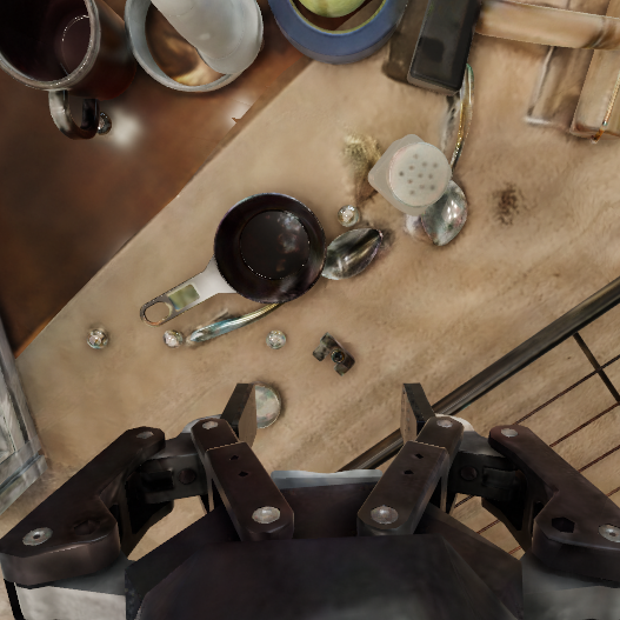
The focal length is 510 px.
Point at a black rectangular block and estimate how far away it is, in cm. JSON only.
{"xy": [432, 50], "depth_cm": 37.1}
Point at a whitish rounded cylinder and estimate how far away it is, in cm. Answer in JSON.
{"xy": [227, 48], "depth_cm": 35.7}
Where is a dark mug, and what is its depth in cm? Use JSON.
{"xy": [31, 50], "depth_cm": 37.0}
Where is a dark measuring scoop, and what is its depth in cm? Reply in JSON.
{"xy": [285, 240], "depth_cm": 44.5}
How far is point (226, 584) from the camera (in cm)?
7.1
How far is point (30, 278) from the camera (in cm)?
46.4
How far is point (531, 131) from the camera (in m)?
0.422
